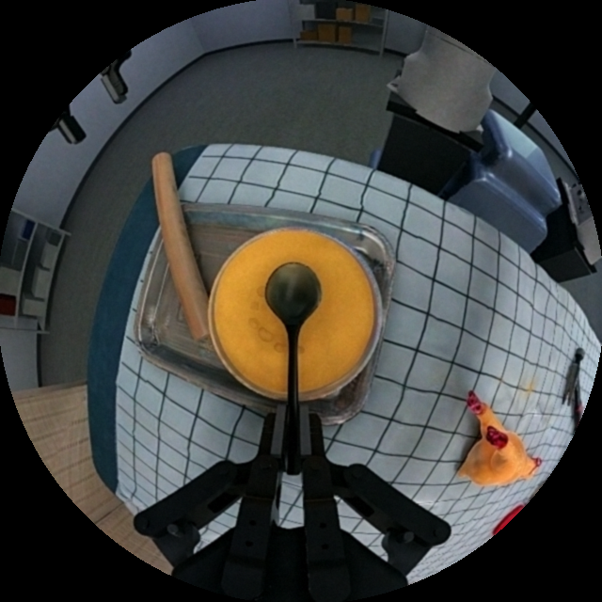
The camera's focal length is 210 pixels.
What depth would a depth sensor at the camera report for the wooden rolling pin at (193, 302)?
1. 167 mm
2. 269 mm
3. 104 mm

1.

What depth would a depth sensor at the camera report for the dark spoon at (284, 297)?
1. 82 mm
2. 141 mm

2.

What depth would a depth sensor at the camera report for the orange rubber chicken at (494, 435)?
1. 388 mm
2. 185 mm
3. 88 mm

3.

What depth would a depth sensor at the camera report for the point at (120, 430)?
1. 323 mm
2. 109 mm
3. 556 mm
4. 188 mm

4.

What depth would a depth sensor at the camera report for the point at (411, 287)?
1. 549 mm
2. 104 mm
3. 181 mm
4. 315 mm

3.

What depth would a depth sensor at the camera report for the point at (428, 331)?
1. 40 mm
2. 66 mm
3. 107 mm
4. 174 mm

4.

